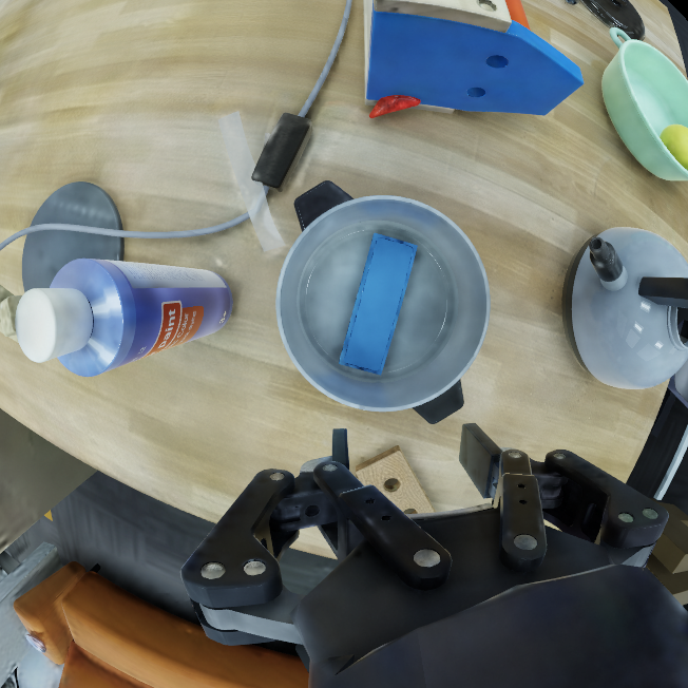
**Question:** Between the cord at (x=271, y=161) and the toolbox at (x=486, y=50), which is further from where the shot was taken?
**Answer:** cord

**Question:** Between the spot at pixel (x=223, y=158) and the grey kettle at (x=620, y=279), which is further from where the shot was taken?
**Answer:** spot at pixel (x=223, y=158)

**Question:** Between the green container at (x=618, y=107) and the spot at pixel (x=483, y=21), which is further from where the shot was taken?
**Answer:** green container at (x=618, y=107)

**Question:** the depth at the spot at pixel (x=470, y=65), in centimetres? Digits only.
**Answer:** 15

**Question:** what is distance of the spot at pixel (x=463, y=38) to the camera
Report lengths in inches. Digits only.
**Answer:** 5

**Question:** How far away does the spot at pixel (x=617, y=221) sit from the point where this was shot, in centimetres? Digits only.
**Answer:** 23

